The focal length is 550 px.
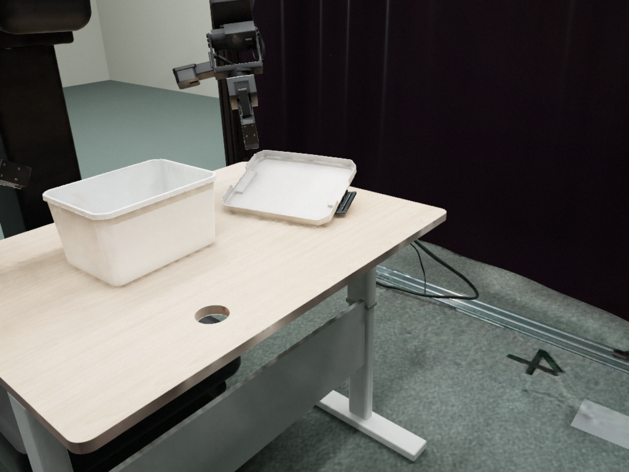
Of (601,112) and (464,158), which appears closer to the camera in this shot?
(601,112)

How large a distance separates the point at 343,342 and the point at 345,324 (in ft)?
0.145

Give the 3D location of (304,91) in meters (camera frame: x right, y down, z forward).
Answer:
(-0.050, -0.715, 2.730)

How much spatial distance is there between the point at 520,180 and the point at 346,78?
943 millimetres

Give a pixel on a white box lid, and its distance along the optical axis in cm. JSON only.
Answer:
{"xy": [298, 185], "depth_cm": 114.3}

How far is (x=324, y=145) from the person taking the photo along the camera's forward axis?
2.746 meters

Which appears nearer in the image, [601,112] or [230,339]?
[230,339]

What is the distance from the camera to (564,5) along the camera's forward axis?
5.879ft

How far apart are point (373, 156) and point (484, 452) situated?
153.6 cm

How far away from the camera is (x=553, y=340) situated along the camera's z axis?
5.597 ft

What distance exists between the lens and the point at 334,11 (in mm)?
2494

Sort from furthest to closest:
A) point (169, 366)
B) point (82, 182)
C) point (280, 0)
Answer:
point (280, 0) → point (82, 182) → point (169, 366)

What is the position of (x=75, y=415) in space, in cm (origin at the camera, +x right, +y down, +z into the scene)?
(-25.8, 19.5, 59.6)

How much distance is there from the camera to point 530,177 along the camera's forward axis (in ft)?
6.627

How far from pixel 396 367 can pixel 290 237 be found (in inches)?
31.32

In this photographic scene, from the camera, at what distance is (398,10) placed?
225.4cm

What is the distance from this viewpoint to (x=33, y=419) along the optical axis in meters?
0.689

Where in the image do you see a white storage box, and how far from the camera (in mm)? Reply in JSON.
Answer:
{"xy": [149, 221], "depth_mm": 853}

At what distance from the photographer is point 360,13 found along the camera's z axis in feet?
7.836
